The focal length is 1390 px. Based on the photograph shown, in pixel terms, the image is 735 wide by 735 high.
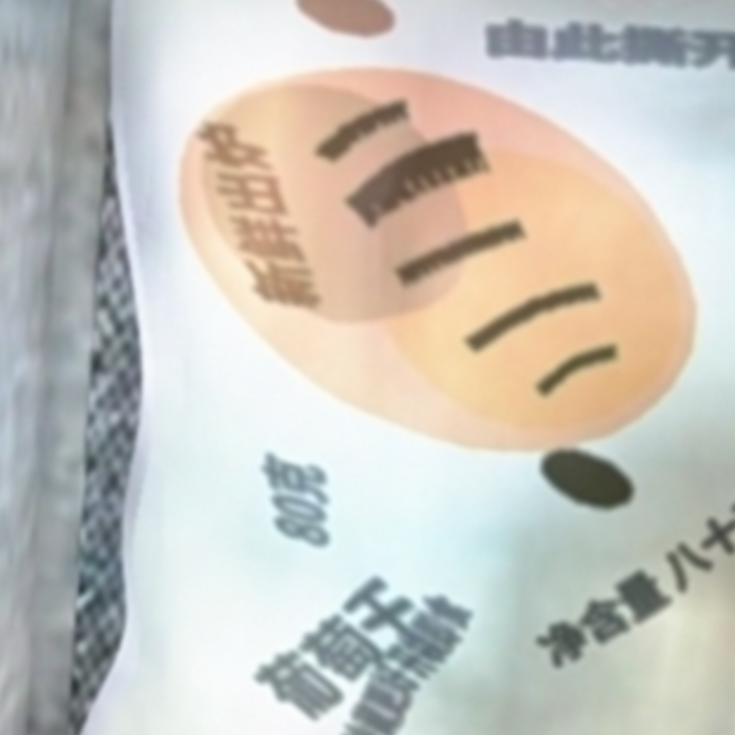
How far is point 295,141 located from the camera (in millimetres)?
166

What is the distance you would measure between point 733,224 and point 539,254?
0.023 metres

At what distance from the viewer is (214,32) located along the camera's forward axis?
0.170m

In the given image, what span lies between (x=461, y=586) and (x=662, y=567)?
0.079 ft

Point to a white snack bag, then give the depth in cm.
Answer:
(510, 506), 16.3 cm

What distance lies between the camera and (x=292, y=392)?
0.554ft

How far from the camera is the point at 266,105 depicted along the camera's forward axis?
168mm

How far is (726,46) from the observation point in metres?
0.157

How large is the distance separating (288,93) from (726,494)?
0.070m

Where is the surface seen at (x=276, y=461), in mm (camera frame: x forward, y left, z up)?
(171, 11, -11)

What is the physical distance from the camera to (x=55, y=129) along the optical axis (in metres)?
0.191

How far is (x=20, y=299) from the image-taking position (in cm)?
18.3

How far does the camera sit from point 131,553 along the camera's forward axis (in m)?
0.186

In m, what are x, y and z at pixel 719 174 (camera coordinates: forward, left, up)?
(0.156, -0.040, 0.022)

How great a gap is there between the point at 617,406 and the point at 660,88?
0.122 ft
